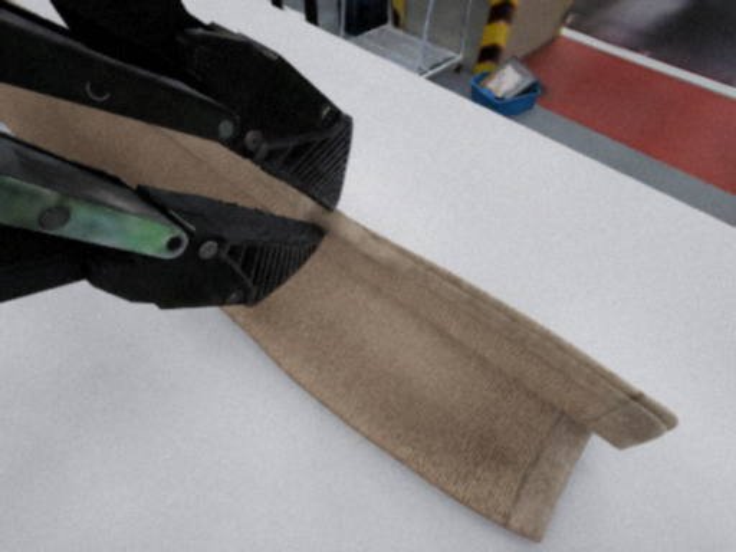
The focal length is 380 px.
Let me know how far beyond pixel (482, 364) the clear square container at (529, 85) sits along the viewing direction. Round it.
61 inches

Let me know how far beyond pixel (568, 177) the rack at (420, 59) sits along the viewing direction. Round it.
56 inches

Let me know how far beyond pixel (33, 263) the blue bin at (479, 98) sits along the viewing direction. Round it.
69 inches

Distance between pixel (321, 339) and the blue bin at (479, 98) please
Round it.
76 inches

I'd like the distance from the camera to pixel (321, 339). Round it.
9 inches

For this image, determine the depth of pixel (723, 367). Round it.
9 inches

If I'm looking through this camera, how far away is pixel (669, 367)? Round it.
9 inches

